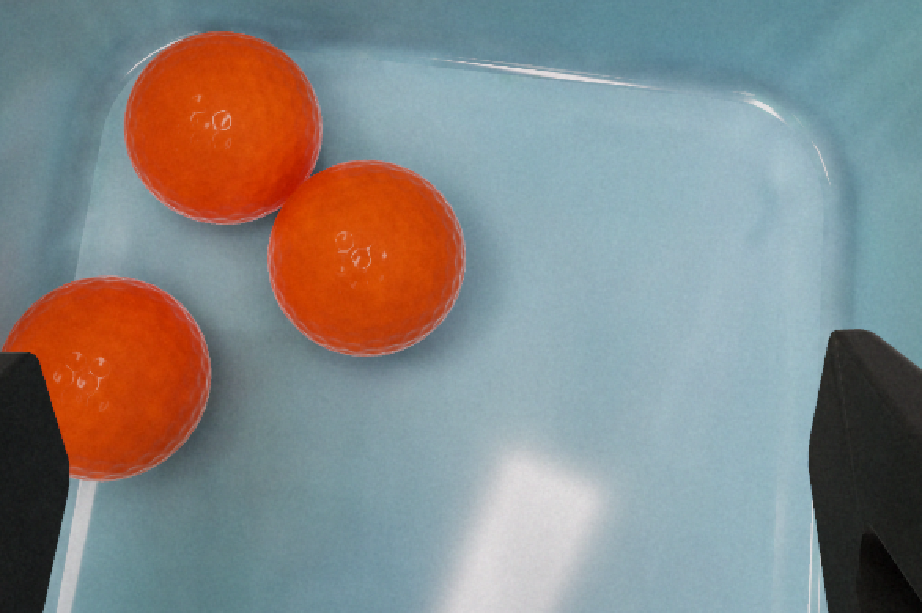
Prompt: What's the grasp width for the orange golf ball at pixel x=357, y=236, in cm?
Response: ~4.2 centimeters

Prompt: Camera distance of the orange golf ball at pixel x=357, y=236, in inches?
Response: ~10.0 inches

